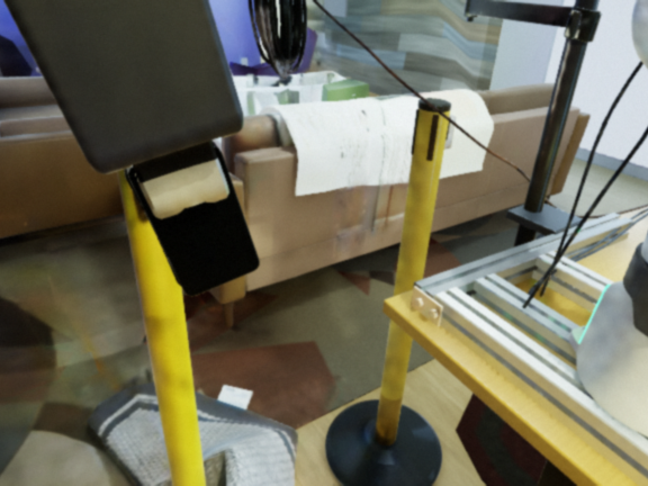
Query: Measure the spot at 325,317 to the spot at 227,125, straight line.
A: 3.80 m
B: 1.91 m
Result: B
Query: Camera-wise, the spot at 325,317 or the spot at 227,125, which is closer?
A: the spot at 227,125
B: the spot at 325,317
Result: A
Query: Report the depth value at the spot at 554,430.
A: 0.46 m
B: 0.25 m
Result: A
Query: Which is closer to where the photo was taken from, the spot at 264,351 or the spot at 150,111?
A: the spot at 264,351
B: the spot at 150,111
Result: B
